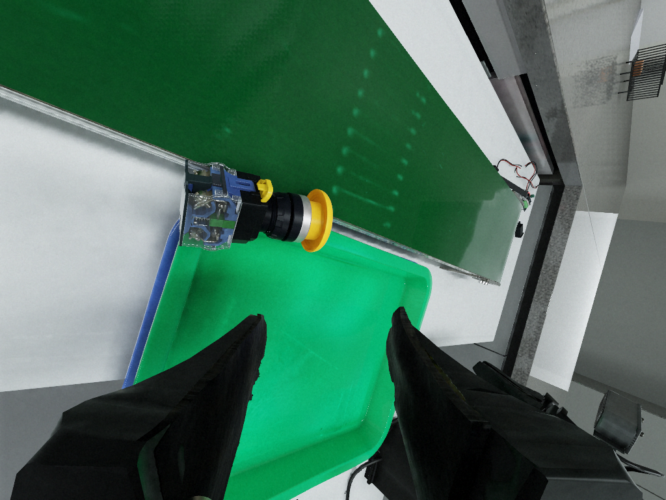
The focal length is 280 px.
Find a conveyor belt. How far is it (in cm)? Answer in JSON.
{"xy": [32, 102], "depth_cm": 10.2}
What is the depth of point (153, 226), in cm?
19.2
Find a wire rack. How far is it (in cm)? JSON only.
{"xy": [630, 86], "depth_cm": 79.8}
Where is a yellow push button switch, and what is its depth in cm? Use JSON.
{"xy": [221, 208], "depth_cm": 12.8}
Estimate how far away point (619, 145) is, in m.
1.119
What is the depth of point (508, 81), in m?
0.489
